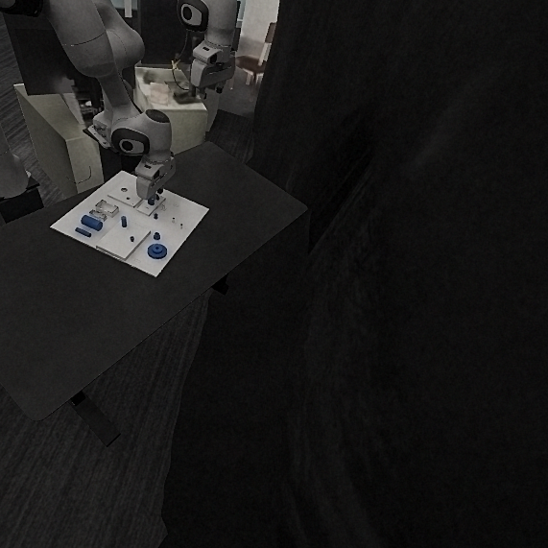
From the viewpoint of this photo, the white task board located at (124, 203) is 1.09m away.
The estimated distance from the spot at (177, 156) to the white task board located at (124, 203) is 0.39m.
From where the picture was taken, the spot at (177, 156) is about 1.36m away.
